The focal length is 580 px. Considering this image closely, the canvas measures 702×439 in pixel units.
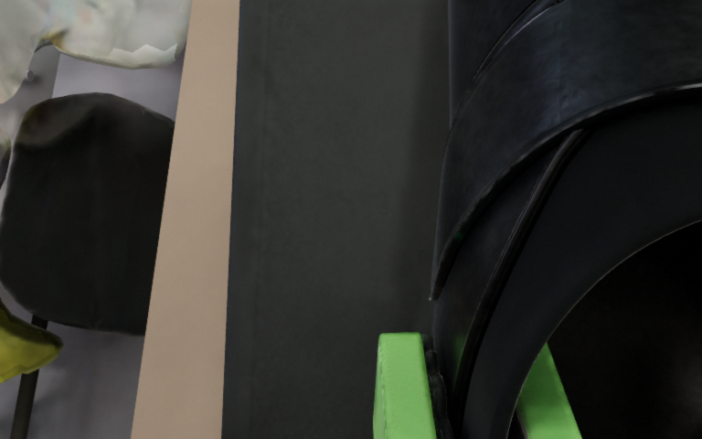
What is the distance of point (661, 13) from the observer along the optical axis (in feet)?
0.222

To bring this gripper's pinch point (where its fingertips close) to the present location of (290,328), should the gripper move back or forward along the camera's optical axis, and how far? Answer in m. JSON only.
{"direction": "forward", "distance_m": 0.092}

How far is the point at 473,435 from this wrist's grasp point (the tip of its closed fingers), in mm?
24

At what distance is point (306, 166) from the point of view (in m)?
0.188

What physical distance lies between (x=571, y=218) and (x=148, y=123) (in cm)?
72.7

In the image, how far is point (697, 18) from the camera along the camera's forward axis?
6.6cm

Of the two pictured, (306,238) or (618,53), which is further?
(306,238)

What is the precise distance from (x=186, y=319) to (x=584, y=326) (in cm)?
20.6

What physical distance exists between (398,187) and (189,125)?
157 mm

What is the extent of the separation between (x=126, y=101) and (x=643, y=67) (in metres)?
0.766

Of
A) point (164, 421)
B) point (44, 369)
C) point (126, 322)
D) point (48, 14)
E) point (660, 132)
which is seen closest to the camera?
point (660, 132)

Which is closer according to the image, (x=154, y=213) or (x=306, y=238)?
(x=306, y=238)

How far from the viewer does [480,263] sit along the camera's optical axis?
3.07 inches

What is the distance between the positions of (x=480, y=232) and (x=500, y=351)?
17mm

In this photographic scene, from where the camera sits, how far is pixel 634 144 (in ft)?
0.209

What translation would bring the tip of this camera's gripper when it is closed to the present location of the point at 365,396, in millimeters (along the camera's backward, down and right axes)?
(-90, 32, -12)

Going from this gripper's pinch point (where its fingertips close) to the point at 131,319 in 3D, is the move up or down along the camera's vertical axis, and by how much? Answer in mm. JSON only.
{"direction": "down", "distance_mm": 91}

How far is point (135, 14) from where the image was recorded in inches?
23.81

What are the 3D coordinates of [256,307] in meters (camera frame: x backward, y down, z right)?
(-0.193, 0.029, -0.031)

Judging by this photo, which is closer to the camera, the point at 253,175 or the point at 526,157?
the point at 526,157

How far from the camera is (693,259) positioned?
0.127 metres

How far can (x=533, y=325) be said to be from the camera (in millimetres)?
66

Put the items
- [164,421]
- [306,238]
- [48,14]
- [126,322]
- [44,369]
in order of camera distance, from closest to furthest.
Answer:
[306,238], [164,421], [48,14], [126,322], [44,369]

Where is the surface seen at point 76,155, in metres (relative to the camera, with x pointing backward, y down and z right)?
(-0.720, -0.079, -0.338)

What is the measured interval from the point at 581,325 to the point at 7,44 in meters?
0.673

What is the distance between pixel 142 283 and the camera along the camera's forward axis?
686mm

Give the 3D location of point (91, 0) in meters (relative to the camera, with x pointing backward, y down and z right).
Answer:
(-0.611, -0.229, -0.271)
